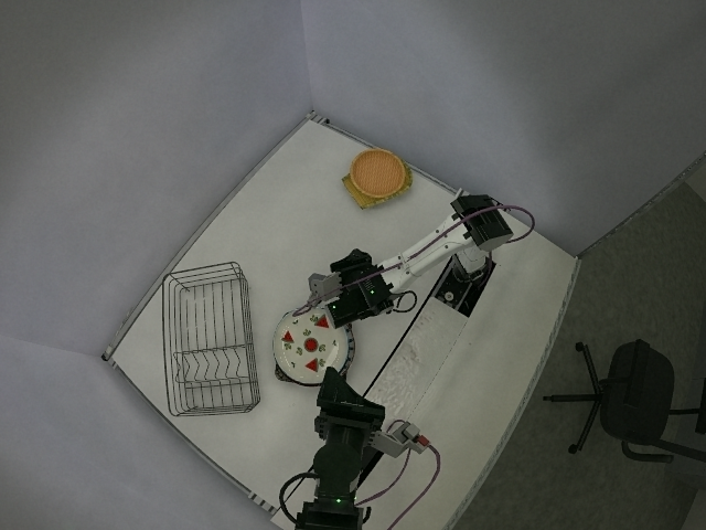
depth reading for the surface at (141, 300) (cm) = 96.4
depth of the flat yellow square near (365, 199) (cm) = 104.9
estimated 3D distance, the flat yellow square near (365, 199) to the surface at (544, 379) (cm) = 140.3
the surface at (544, 379) vs the surface at (231, 228) closest = surface at (231, 228)
point-to-point distance the round woven disc near (366, 167)–the surface at (353, 212) (cm) = 16.2
lens-to-round woven disc near (366, 167) distance (cm) = 107.1
the surface at (628, 337) depth (from camera) (cm) = 162.2
Euclidean distance the surface at (628, 337) to the surface at (313, 167) (cm) = 211.9
